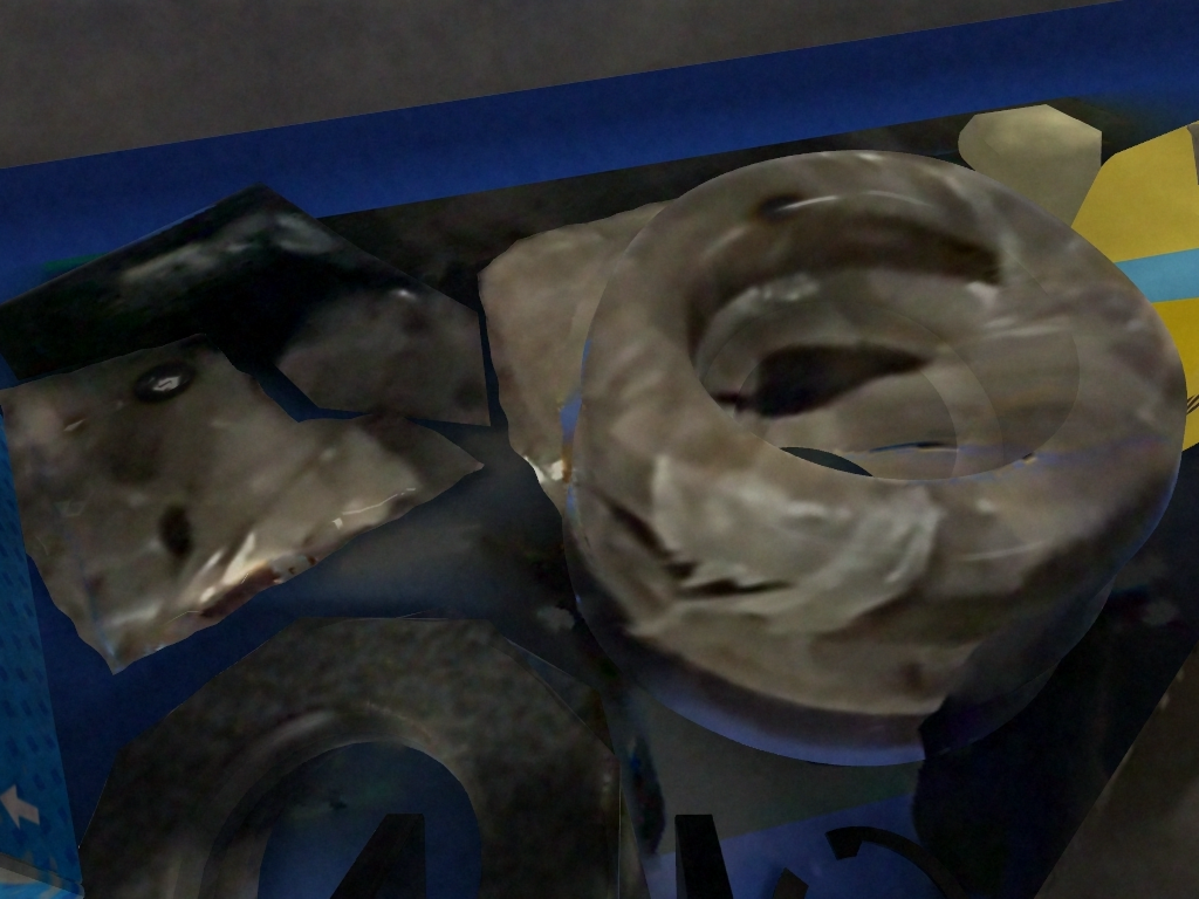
The real width of the wrapped brown rings at (920, 267) is about 0.140 metres.
